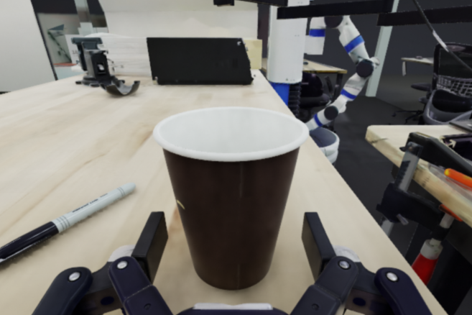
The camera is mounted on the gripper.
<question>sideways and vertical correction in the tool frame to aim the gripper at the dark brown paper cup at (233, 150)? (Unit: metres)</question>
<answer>left 0.002, then up 0.024</answer>
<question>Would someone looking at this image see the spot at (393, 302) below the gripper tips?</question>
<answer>yes</answer>
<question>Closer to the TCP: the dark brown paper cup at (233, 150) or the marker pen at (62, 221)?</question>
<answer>dark brown paper cup</answer>
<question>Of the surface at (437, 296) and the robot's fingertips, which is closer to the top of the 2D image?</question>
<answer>the robot's fingertips</answer>
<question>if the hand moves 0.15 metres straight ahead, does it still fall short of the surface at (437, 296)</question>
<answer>no</answer>
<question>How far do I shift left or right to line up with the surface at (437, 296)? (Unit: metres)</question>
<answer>right 0.306</answer>
